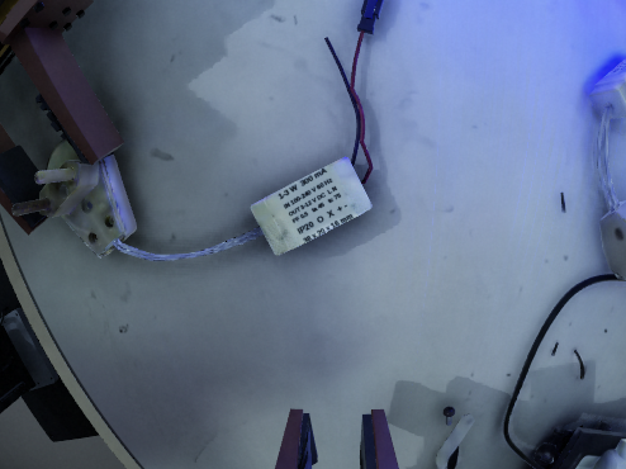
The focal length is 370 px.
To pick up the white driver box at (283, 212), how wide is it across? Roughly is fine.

2 centimetres

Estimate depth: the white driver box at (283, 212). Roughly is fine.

13 centimetres

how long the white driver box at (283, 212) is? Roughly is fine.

4 centimetres

